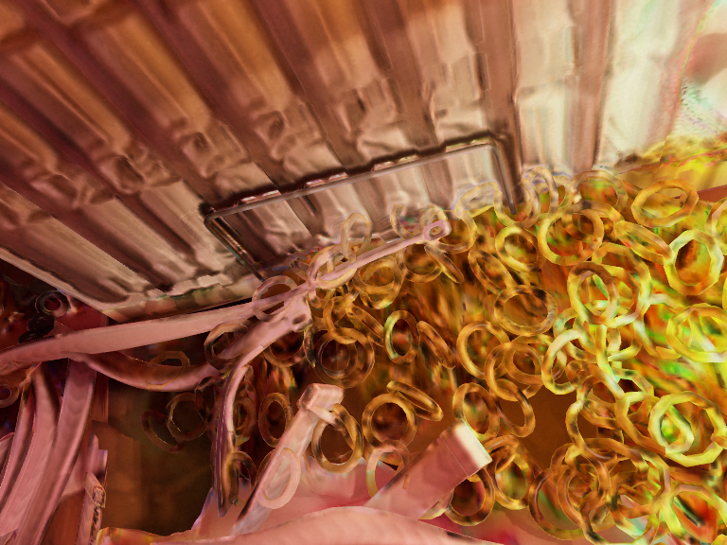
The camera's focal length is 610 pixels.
What depth does the camera see the surface at (34, 230) at in cm? Answer in a sentence.
=> The image puts the surface at (34, 230) at a depth of 29.3 centimeters.
What depth does the camera see the surface at (84, 242) at in cm? Answer in a sentence.
=> The image puts the surface at (84, 242) at a depth of 30.9 centimeters.
What depth does the camera see the surface at (9, 59) at in cm? Answer in a sentence.
=> The image puts the surface at (9, 59) at a depth of 20.5 centimeters.
